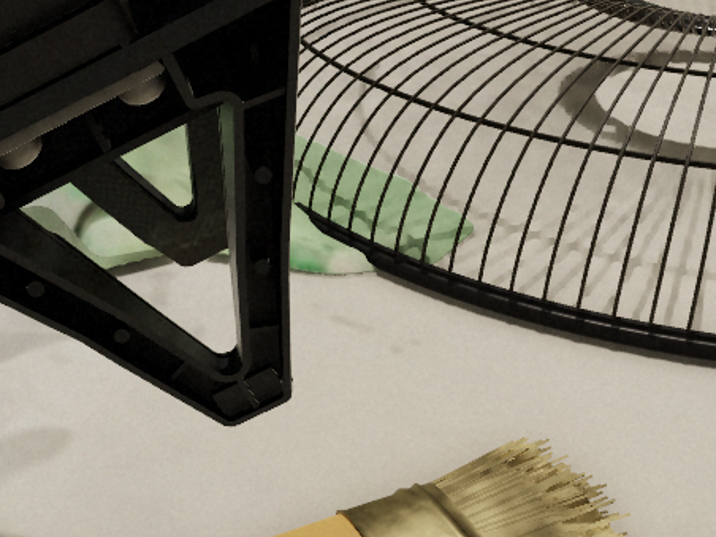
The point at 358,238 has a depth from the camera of 43.2 cm.
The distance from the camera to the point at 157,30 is 14.1 cm.
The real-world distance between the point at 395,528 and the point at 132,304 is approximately 13.0 cm.
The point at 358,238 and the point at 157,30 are 29.3 cm apart.
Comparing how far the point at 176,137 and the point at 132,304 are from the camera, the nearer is the point at 132,304.
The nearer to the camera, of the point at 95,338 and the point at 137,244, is the point at 95,338.
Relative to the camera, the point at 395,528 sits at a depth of 28.4 cm.
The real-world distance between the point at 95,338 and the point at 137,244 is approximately 25.1 cm.
